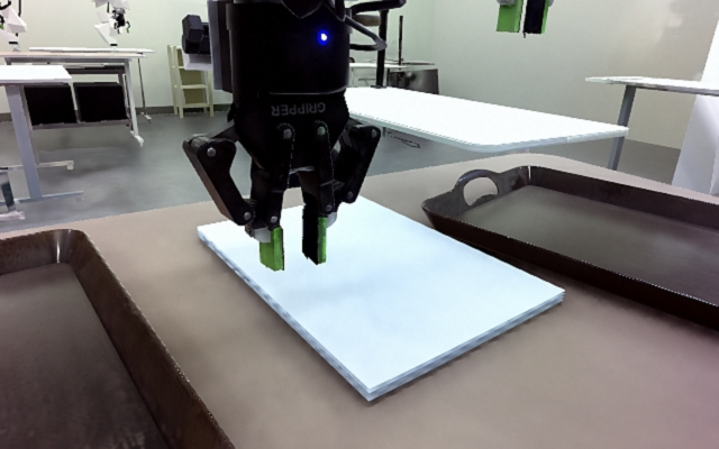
Q: How far is the brown tray at x=539, y=225 from where the picture was taken? (Unit: m) A rough figure will do.
A: approximately 0.56 m
Q: Say whether the point at x=139, y=226 is located less than 1 m from the camera that shot this.
A: yes
Q: Please report the distance between the lens and the point at x=617, y=383. (Unit: m) A rough figure will do.
A: approximately 0.31 m
Q: Depth check: which is nearer the camera, the point at x=634, y=210 or the point at x=718, y=348?
A: the point at x=718, y=348
Q: Say how far the brown tray at x=539, y=225 is from the point at x=718, y=348. (Unit: m) A rough figure will do.
A: approximately 0.23 m
Q: Let me know whether the point at x=264, y=437 is farther from the camera than 0.6 m.
A: no
Q: Could you estimate how far the point at x=576, y=266 is from the camera? (Unit: m) A rough figure will do.
A: approximately 0.42 m
Q: Need depth of the point at x=184, y=289 from the camera. (Unit: m) A rough figure will do.
A: approximately 0.41 m
